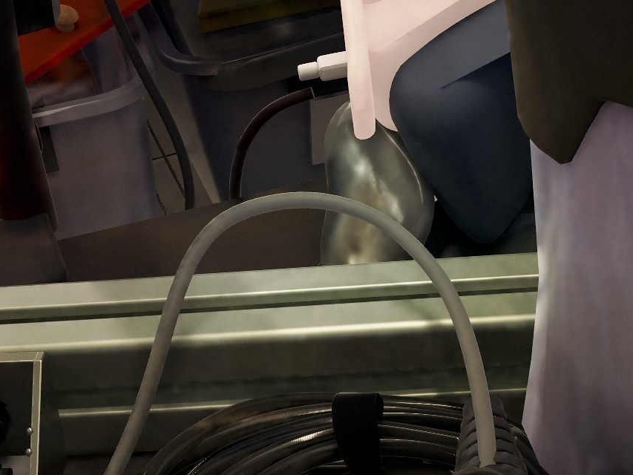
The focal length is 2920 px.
Estimate depth: point column 133, row 0.
Answer: Around 82.0 in.
Could you check which is nearer to the camera, the grey cable at column 366, row 211 or point column 145, row 262?
Answer: The grey cable at column 366, row 211.
how far is it the grey cable at column 366, row 211 to point column 403, row 272
Answer: Around 1.1 in.
What's the camera depth reading for point column 122, row 25?
Answer: Around 78.5 in.
In this picture, how far from the camera is point column 233, row 235?
Answer: Around 39.5 in.
How distant is point column 456, row 133 from point column 233, row 235?
Answer: Around 4.4 in.
